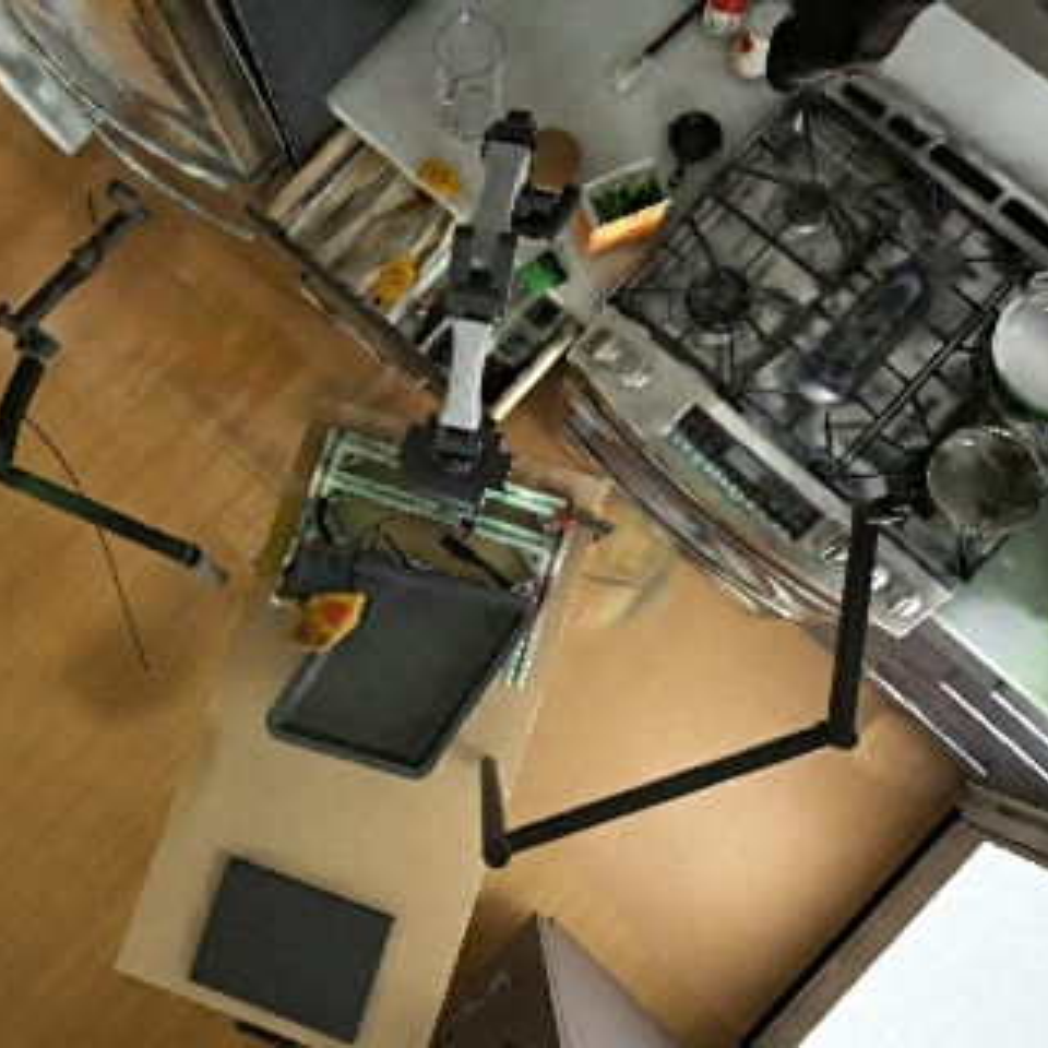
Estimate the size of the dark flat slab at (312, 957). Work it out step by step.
True size ≈ 34.1 cm
Opposite edges: (206, 918), (376, 981)
Apparent size = √((376 − 206)² + (981 − 918)²) = 181 px
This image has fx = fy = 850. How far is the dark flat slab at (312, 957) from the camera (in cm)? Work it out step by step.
Distance from the camera = focal length × true size / apparent size = 850 × 34.1 / 181 = 160.1 cm
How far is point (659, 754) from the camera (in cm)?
231.8
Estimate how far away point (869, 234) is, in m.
1.542
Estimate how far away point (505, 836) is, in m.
1.012
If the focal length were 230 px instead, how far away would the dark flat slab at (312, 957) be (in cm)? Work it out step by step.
Distance from the camera = focal length × true size / apparent size = 230 × 34.1 / 181 = 43.3 cm
